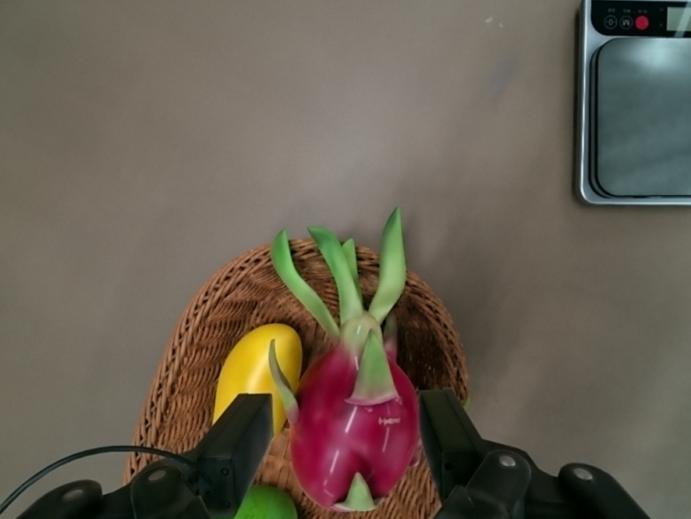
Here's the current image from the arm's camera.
distance gripper fingertips→the electronic scale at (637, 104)?
A: 66 cm
B: 35 cm
C: 124 cm
B
How far off is the pink dragon fruit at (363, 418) from whoever took this picture?
A: 32 cm
B: 21 cm
B
How far forward of the tool tip is point (383, 190), along the tool axis?
A: 16 cm
B: 76 cm
C: 8 cm
D: 35 cm
A
Estimate the straight-line distance from the gripper tips to point (311, 25).
A: 33 cm
B: 105 cm
C: 59 cm
A
What vertical offset, in the gripper frame, lies between the pink dragon fruit and the gripper's approach axis?
A: down: 4 cm
B: up: 4 cm
A
From fingertips to point (1, 218), what's the distance?
A: 40 cm
B: 75 cm
A
Would a move to the left bring the gripper in line with point (383, 190)?
A: No
B: Yes
A
